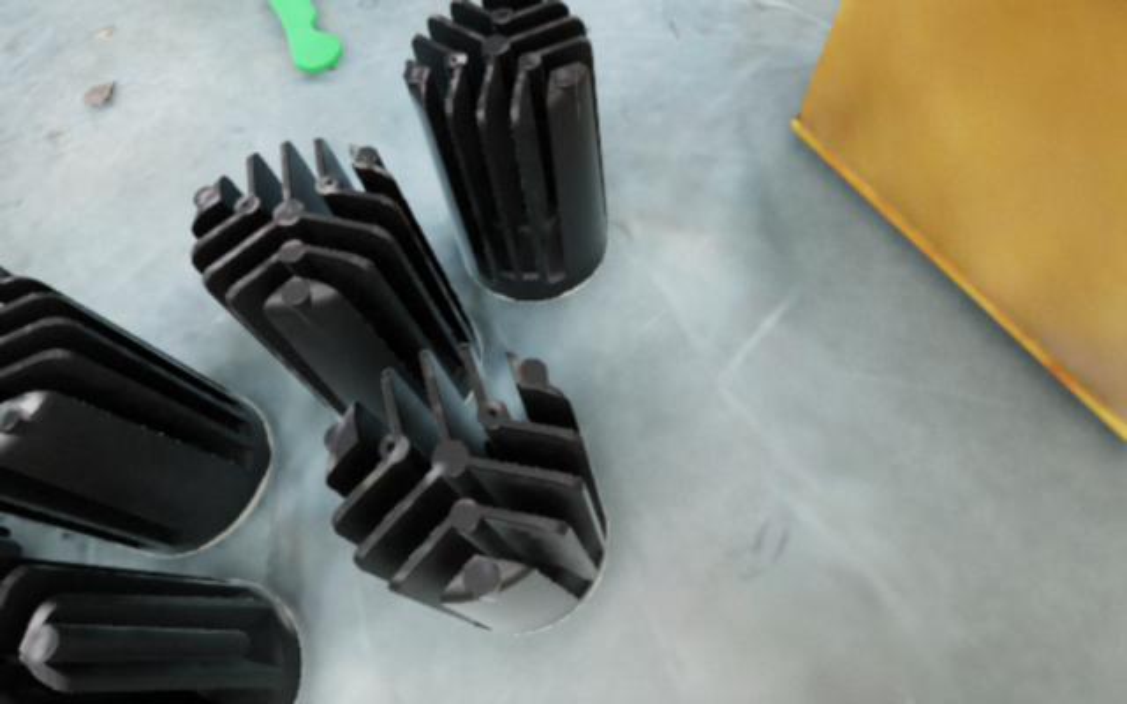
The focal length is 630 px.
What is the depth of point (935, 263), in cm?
19.2
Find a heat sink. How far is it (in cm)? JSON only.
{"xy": [511, 189], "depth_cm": 16.6}
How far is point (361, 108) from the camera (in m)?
0.245
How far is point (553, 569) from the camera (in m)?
0.139
